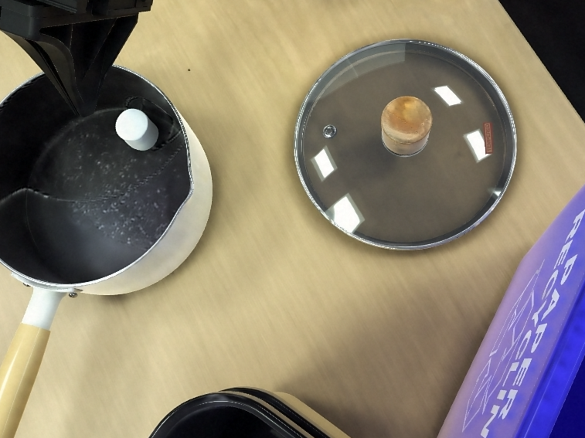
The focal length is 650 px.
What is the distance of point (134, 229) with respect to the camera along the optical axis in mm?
523

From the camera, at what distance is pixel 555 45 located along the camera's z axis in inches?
50.86

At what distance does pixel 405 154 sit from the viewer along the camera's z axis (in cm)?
48.2

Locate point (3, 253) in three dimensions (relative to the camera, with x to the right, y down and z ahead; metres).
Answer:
(-0.205, 0.025, 0.464)

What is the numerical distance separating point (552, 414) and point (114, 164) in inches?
16.87

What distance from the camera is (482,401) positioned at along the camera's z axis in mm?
324

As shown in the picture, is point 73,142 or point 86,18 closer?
point 86,18

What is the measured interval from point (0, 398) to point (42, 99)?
22.3 centimetres

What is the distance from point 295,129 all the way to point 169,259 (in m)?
0.141

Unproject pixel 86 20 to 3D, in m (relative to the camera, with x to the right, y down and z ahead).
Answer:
(-0.113, -0.109, 0.359)

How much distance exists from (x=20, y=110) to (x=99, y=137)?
0.068 m

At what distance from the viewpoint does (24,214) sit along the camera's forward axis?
533 millimetres

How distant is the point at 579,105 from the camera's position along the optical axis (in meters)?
1.263

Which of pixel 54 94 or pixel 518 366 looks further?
pixel 54 94

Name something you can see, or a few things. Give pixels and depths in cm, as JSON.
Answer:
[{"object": "small white cylinder", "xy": [137, 131], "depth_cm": 51.0}, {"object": "clear glass pot lid", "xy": [402, 118], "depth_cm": 46.0}]

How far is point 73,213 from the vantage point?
0.532 metres

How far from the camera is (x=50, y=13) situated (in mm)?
328

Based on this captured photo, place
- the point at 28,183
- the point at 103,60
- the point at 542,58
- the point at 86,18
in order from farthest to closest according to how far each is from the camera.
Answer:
the point at 542,58, the point at 28,183, the point at 103,60, the point at 86,18
